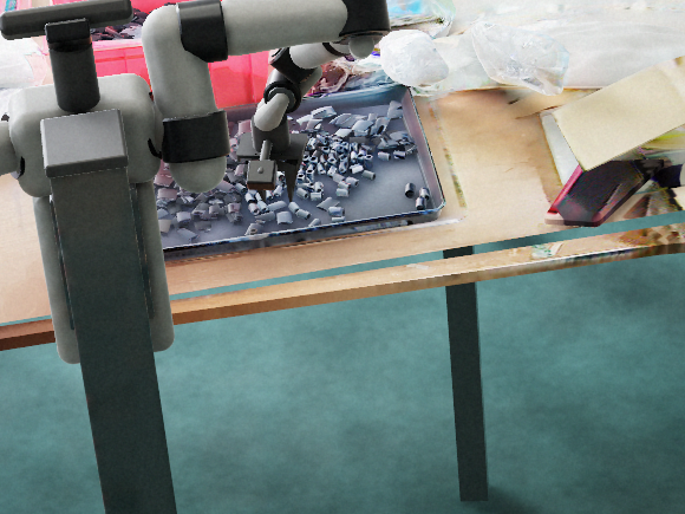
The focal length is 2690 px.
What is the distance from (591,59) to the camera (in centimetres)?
448.0

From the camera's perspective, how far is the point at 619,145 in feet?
13.725

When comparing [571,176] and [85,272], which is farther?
[571,176]

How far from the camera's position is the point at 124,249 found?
11.823ft

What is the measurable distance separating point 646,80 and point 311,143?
1.804 feet

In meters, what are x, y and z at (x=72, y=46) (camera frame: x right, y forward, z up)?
(-0.363, 3.617, 0.283)

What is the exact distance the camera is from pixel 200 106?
367.7cm

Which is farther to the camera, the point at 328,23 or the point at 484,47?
the point at 484,47

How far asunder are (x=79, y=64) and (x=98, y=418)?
503mm

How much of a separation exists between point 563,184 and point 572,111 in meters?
0.124

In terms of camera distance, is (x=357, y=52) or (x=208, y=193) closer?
(x=357, y=52)

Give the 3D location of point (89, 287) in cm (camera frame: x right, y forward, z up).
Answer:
(-34.2, 362.9, -4.1)

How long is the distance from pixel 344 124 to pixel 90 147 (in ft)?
3.146

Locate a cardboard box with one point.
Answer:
(652,93)

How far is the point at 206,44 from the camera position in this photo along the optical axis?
3662 millimetres

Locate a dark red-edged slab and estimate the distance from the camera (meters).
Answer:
(588, 203), 4.178 meters

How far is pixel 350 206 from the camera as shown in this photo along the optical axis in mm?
4249

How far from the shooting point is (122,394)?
373.4 centimetres

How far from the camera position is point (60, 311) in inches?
149.92
